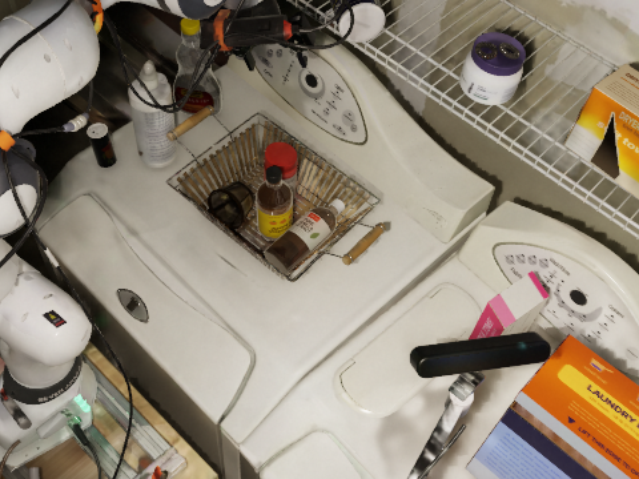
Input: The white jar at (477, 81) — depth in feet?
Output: 4.4 feet
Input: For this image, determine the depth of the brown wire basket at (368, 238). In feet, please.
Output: 4.6 feet
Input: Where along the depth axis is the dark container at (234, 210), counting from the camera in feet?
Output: 5.2 feet
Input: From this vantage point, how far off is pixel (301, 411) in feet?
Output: 4.6 feet
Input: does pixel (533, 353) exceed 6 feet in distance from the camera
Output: no
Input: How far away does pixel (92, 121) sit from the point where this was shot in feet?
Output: 9.5 feet
